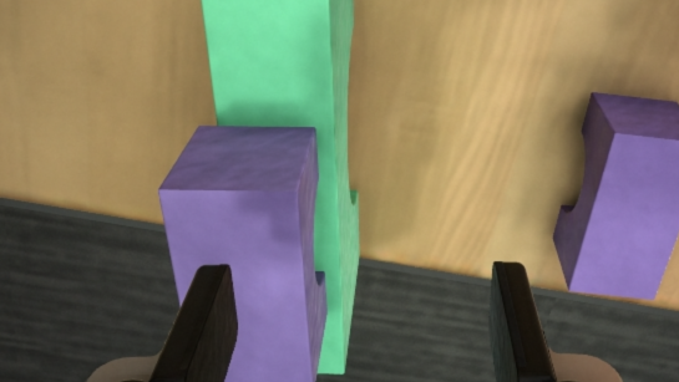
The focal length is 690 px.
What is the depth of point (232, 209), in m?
0.18
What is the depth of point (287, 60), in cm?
20.2
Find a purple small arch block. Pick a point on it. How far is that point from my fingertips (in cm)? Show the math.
Where the fingertips would meet: pixel (363, 282), depth ≈ 16.6 cm
Purple small arch block: pixel (623, 148), depth ≈ 25.4 cm
Forward = object depth - fingertip depth = 25.4 - 16.6 = 8.8 cm
Right of the fingertips ≈ 9.2 cm
Down from the fingertips ≈ -3.1 cm
Straight-line distance = sqrt(forward^2 + right^2 + down^2) = sqrt(8.8^2 + 9.2^2 + (-3.1)^2) = 13.1 cm
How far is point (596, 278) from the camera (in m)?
0.28
